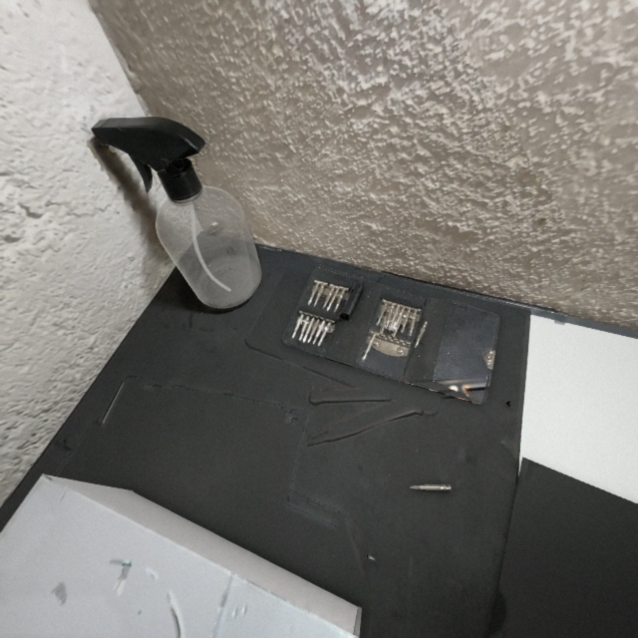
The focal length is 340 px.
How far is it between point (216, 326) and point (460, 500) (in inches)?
11.04

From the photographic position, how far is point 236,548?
0.253 metres

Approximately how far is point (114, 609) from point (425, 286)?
13.76 inches

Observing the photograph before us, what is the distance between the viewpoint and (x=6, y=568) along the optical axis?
0.187 meters

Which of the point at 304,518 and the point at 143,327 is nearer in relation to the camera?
the point at 304,518

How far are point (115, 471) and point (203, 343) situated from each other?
0.138 meters

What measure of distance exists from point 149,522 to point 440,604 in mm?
203

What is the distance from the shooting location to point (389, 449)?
29.4 centimetres

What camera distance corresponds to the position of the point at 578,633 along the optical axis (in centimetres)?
22.2

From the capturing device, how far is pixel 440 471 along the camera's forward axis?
0.281 metres

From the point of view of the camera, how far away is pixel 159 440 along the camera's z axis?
1.042ft

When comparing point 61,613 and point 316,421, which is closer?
point 61,613

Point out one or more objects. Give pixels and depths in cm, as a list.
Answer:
- clear spray bottle [210, 232]: 30.5 cm
- black screwdriver bit case [373, 345]: 34.1 cm

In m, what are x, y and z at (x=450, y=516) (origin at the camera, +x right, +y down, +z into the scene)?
(0.100, 0.151, 0.264)

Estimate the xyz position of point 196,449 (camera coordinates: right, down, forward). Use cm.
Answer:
(-11.0, 11.7, 31.0)

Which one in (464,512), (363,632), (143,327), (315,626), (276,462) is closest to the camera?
(315,626)

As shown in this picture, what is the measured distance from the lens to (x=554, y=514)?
0.840ft

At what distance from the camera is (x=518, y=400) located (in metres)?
0.304
